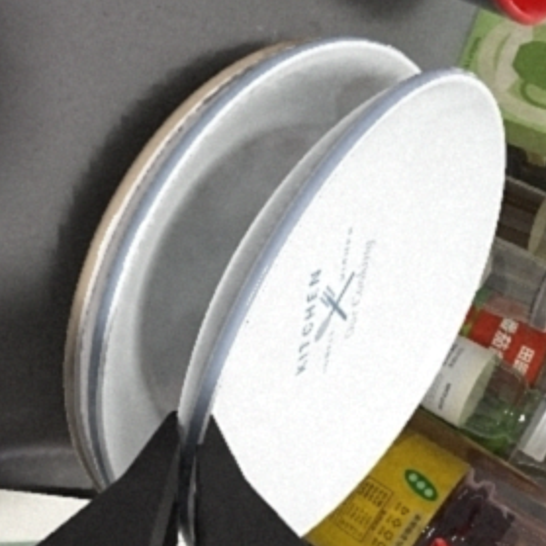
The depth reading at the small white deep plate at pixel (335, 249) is 15.5 cm.
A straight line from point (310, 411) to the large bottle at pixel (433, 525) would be 13.7 cm long.
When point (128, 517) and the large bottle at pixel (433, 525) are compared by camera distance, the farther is the large bottle at pixel (433, 525).
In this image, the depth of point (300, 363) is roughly 16.9 cm.
